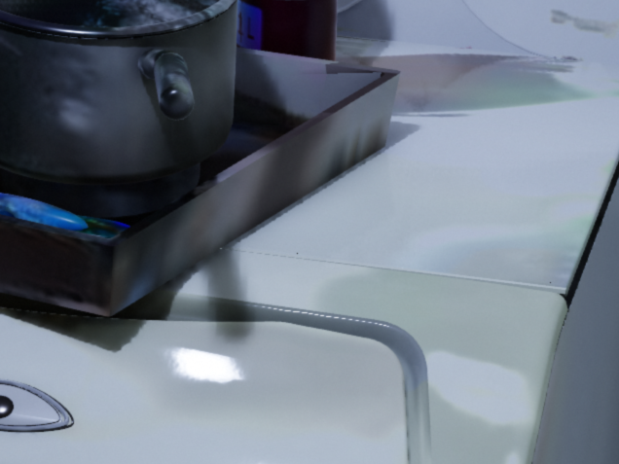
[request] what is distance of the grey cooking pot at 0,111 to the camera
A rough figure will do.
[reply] That's 10 feet.
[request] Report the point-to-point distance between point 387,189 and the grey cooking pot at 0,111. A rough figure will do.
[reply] Around 1 foot.
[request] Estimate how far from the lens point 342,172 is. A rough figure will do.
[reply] Somewhere near 11 feet.
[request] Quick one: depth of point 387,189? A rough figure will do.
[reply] The depth is 11 feet.
